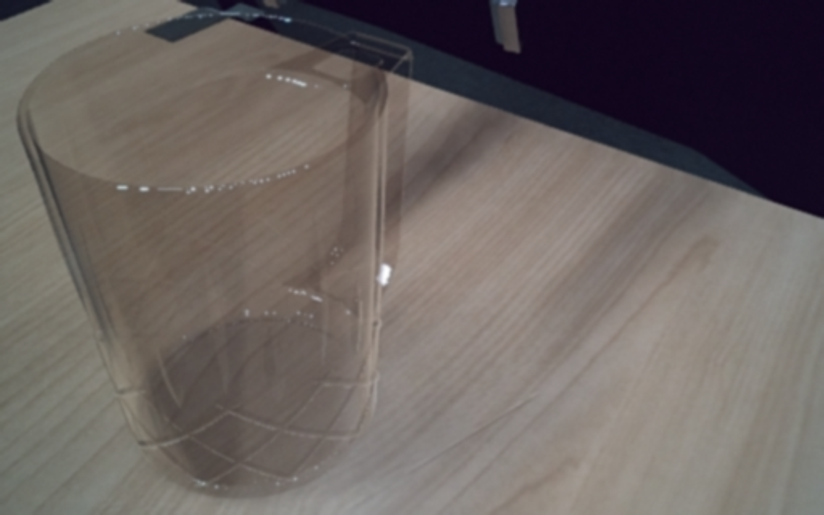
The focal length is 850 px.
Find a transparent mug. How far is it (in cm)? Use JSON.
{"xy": [197, 129], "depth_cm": 22.6}
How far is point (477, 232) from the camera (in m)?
0.306
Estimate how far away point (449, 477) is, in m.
0.225
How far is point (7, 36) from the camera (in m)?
0.422
